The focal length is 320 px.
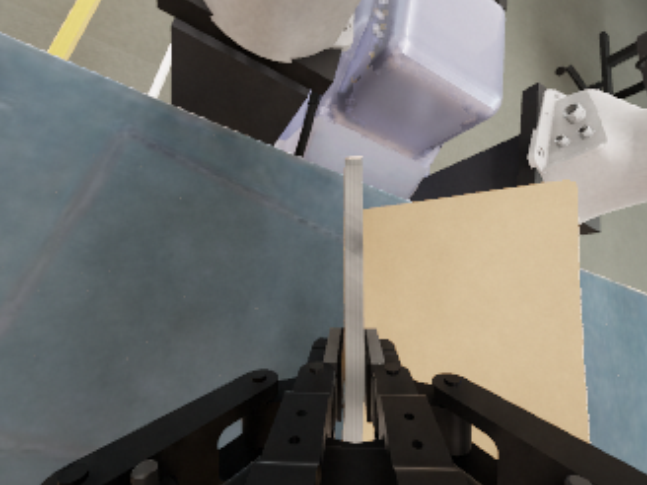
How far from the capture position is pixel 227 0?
263mm

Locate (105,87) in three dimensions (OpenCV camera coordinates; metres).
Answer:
(-0.176, -0.127, 0.261)

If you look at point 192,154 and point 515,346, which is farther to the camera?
point 192,154

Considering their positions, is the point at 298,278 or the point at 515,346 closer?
the point at 515,346

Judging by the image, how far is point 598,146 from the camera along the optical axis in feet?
1.29

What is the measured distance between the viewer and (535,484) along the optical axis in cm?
7.4

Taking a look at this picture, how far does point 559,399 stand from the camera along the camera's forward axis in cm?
16.6

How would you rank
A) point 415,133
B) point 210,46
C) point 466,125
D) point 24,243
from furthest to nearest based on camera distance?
1. point 415,133
2. point 466,125
3. point 210,46
4. point 24,243

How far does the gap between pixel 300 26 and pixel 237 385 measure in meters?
0.29

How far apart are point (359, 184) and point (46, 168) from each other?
0.25m

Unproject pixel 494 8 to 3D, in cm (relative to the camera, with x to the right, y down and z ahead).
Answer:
(26.0, -35.7, 45.9)

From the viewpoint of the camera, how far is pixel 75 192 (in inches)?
9.63

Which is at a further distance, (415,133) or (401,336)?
(415,133)

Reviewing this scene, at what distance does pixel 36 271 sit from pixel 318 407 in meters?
0.25

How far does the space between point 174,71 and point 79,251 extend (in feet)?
0.74

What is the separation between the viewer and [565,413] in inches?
6.47

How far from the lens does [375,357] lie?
0.395 feet

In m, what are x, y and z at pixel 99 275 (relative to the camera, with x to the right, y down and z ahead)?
(-0.164, 0.023, 0.245)

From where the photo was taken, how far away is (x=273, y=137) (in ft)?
1.44

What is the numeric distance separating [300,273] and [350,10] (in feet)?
0.82

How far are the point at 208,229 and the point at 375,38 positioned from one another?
340 mm

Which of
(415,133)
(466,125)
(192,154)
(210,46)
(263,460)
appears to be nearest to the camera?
(263,460)

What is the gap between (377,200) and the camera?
1.176 feet
